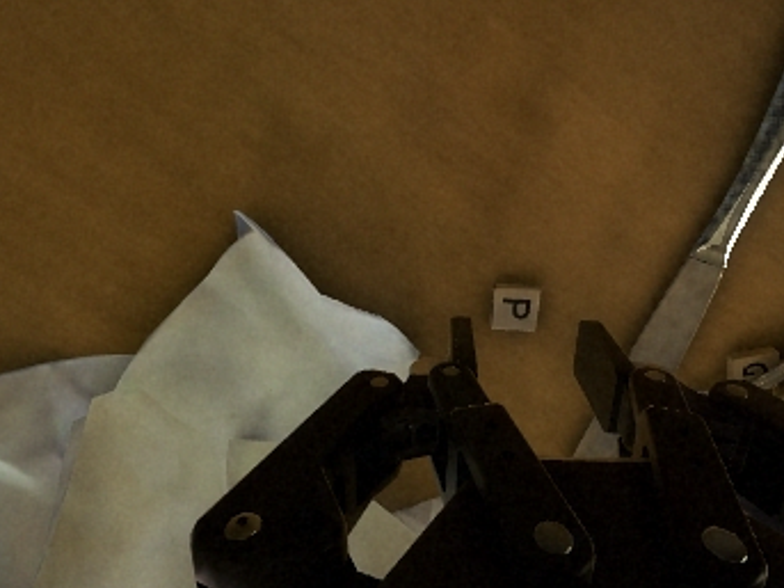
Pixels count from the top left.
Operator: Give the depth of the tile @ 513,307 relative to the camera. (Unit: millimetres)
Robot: 189 millimetres
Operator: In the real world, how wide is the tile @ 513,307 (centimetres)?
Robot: 1.9 centimetres
